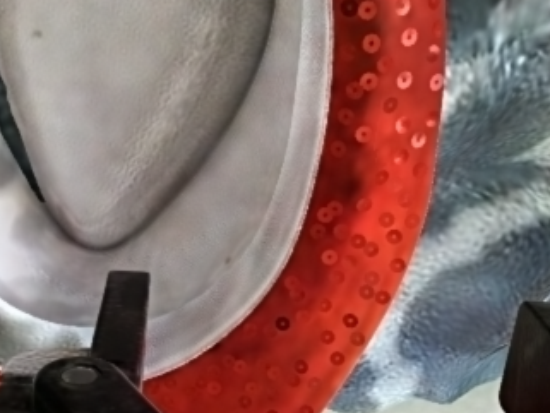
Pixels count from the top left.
Query: depth check: the spot at <456, 371> vs the spot at <86, 377>, which is farther
Answer in JSON.
Result: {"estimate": "spot at <456, 371>"}
Query: Can you tell how far the spot at <547, 343> is from the camera? Report lengths in centimeters. Round it. Answer in JSON.
Result: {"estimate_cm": 15}
Query: Not the pixel distance, the real one: how far is the spot at <117, 381> from the spot at <343, 7>? Report lengths in centimeters. Round it. Answer in JSON.
Result: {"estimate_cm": 15}
Query: What's farther from the viewpoint: the spot at <343, 7> or the spot at <117, 381>? Answer in JSON.
Result: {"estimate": "spot at <343, 7>"}
Query: i need the depth for the spot at <91, 101>
Report lengths in centimeters. Round it. Answer in JSON.
Result: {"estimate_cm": 34}
